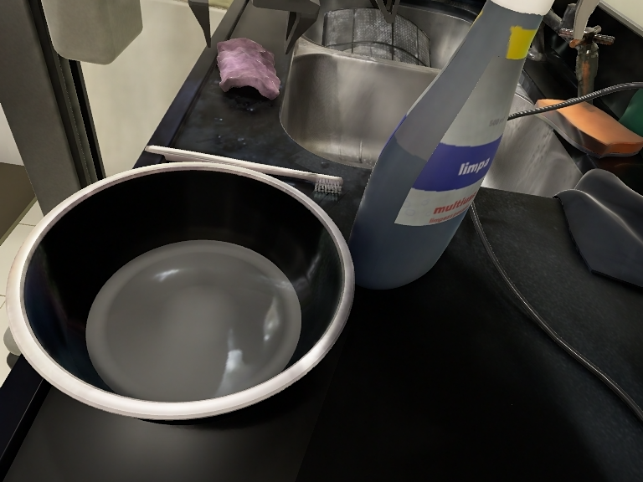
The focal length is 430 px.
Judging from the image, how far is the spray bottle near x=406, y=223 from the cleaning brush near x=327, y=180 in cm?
14.4 cm
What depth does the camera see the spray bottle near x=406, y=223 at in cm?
27.4 cm
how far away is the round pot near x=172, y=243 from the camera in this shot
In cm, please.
31.1 cm
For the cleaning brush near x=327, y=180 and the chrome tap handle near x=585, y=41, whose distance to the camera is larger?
The chrome tap handle
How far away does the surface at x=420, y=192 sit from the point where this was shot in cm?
25.9 cm
